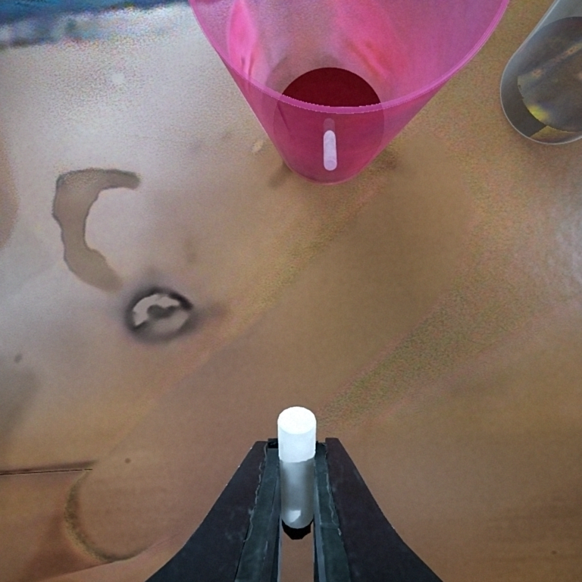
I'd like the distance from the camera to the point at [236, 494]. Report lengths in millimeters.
71 mm
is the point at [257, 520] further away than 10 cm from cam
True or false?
False
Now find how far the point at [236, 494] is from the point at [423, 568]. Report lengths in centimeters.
3.0 cm
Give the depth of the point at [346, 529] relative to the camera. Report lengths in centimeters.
6.0 cm
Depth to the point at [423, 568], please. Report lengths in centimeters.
5.2 cm
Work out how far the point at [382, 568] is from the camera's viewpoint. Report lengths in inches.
2.0 in
